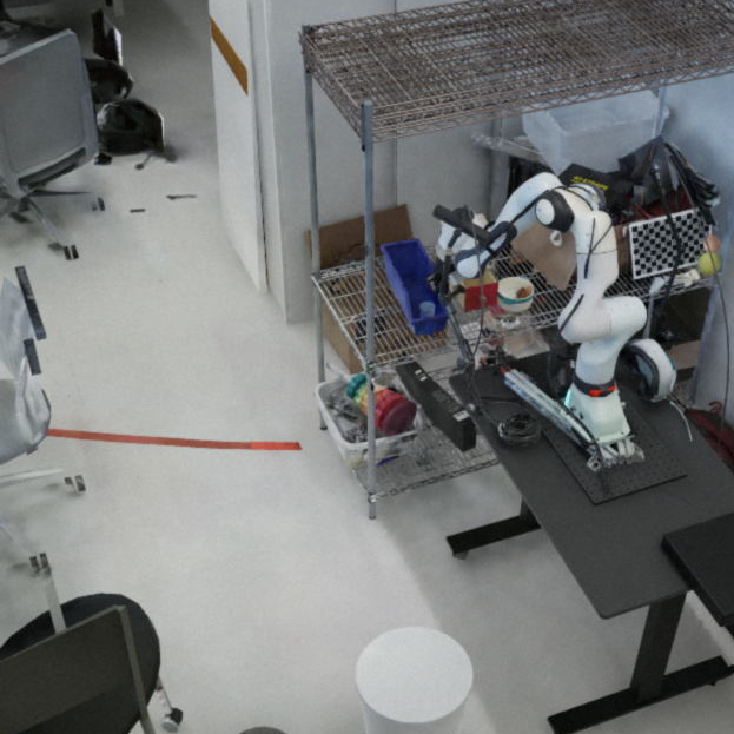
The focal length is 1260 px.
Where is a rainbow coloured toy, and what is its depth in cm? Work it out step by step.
Position in the image: (408, 409)
Edge pixels: (384, 434), (414, 404)
Size in the image = √((414 − 384)² + (434 − 404)²) = 42 px
Physical size ≈ 15.1 cm
Depth = focal length × physical size ÷ size in the image = 1260 × 15.1 ÷ 42 = 453.0 cm
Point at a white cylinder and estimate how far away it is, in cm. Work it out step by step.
Position in the image: (389, 675)
Edge pixels: (355, 687), (464, 715)
Size in the image = √((464 − 355)² + (715 − 687)²) = 113 px
Physical size ≈ 32.2 cm
Depth = focal length × physical size ÷ size in the image = 1260 × 32.2 ÷ 113 = 359.0 cm
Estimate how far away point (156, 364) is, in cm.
505.2
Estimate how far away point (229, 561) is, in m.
4.295
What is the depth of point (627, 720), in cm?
387.5
